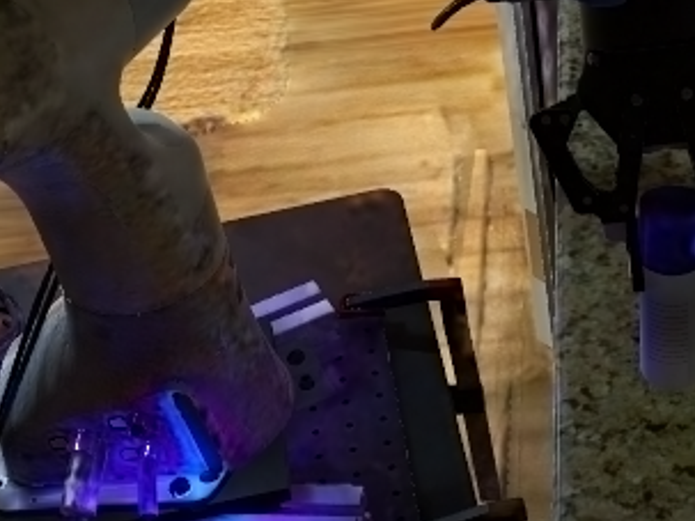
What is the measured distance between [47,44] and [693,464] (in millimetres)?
439

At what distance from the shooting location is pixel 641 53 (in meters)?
0.790

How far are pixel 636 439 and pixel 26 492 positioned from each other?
41.2 centimetres

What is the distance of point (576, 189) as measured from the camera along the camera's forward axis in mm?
804

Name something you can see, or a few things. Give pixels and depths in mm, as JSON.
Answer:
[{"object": "blue capped small bottle", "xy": [666, 322], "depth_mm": 820}]

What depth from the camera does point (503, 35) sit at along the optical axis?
1.927 meters

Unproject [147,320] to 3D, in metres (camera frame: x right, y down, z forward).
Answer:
(-0.124, 0.037, 0.962)

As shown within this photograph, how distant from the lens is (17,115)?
801 mm

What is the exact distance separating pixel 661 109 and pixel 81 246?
35.2 cm

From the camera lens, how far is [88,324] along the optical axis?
3.202 ft

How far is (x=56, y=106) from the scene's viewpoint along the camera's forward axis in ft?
2.694

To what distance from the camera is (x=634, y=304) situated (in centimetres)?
102.3

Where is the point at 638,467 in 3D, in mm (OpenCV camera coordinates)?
(174, 123, 911)

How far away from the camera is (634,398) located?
3.137 feet
